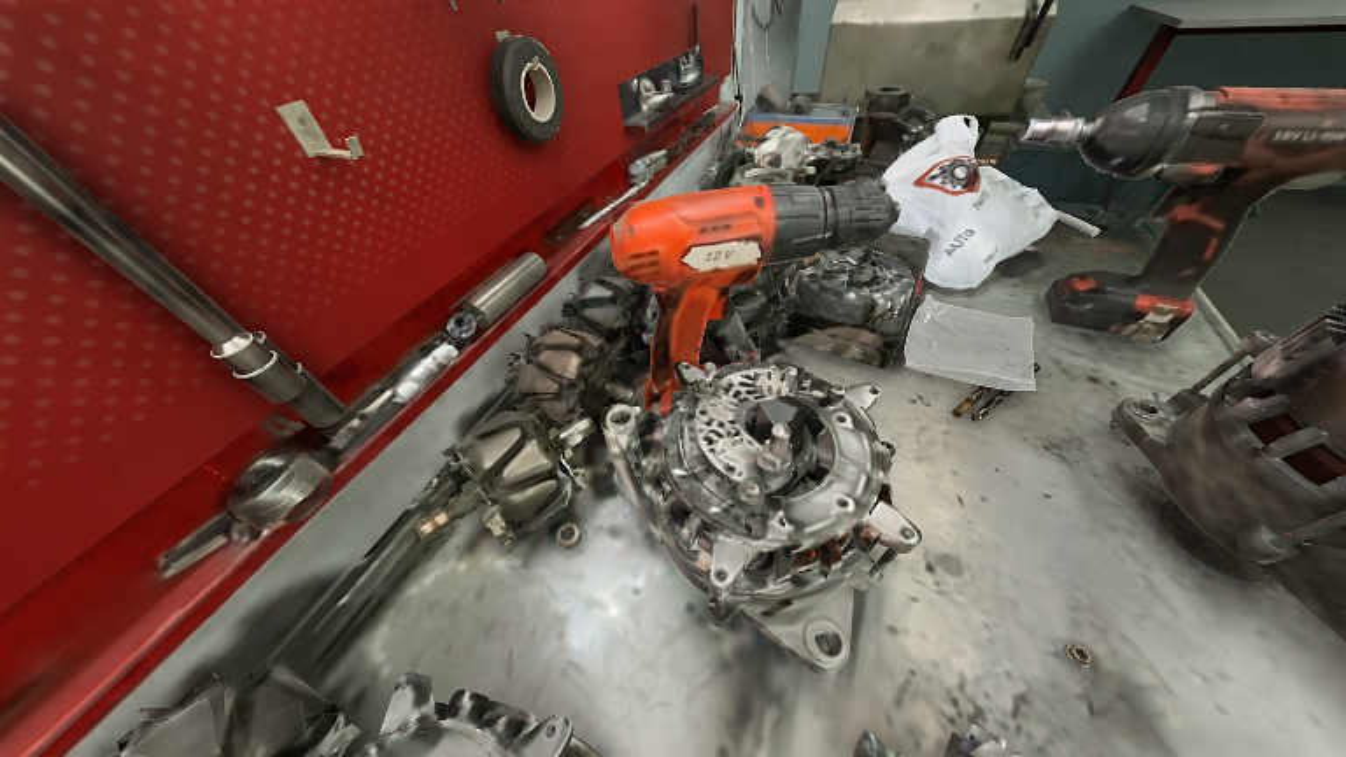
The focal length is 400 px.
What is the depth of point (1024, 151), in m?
0.569
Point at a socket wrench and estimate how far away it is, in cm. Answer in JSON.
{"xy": [255, 368], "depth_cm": 17.3}
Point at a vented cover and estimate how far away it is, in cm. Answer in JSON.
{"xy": [854, 272], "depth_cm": 40.7}
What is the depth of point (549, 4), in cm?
31.4
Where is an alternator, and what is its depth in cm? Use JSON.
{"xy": [805, 509], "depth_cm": 18.5}
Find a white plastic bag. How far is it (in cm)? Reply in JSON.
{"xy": [942, 179], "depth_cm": 50.5}
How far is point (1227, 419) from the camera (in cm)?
22.9
